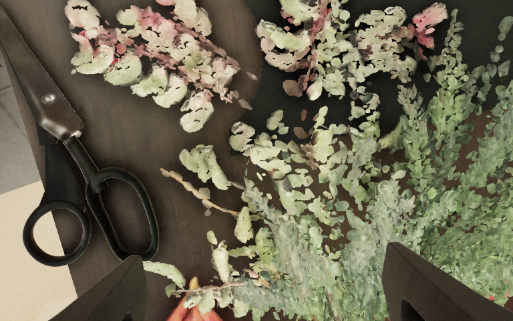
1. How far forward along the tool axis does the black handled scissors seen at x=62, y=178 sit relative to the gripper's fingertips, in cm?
12.5cm
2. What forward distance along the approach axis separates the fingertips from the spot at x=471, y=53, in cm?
19.5cm
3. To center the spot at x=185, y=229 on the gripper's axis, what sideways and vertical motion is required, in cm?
Left: 4.6cm / down: 9.1cm
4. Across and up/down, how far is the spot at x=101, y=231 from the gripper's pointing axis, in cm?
Left: 9.8cm / down: 8.7cm
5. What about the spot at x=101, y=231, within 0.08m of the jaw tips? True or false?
False
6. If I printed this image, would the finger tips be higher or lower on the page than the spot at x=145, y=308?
Higher
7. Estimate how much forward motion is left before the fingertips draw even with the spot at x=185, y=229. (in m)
0.131m
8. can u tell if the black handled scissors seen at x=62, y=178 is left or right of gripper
Left
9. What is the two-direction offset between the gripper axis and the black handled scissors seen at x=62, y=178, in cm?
Left: 11.4cm / down: 4.8cm
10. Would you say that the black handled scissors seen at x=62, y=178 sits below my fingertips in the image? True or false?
False
